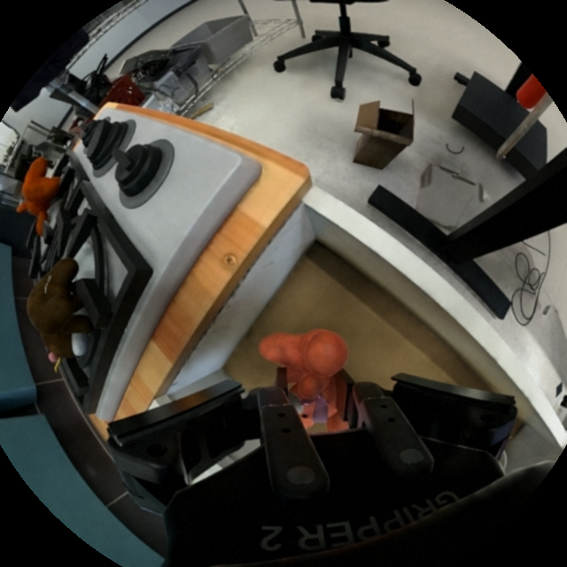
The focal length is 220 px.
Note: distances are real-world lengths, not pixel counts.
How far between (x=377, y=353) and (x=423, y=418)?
0.095 metres

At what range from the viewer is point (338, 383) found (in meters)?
0.112

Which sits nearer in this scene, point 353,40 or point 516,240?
point 516,240

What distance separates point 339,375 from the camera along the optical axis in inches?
4.40

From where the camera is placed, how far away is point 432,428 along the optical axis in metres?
0.064

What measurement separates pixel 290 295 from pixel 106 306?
0.136m

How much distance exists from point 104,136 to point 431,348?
0.322m

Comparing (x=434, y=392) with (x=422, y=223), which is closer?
(x=434, y=392)

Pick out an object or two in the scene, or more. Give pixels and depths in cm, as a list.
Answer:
- orange brown plush toy (46, 191): 10.9 cm
- carton (380, 143): 51.2 cm
- dark brown plush toy (67, 332): 8.4 cm
- stove knob (130, 164): 9.1 cm

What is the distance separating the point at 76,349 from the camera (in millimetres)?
91

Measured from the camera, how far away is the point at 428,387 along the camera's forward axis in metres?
0.071

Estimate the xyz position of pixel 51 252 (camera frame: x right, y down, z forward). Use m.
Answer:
(-0.214, -0.028, 0.127)

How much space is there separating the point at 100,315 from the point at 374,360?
0.192 meters

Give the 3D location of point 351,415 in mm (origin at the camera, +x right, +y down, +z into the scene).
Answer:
(32, 61, 89)

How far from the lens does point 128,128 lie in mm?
122

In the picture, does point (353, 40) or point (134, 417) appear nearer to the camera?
point (134, 417)

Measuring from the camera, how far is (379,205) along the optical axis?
60.0 cm

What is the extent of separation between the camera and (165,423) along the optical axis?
0.177ft
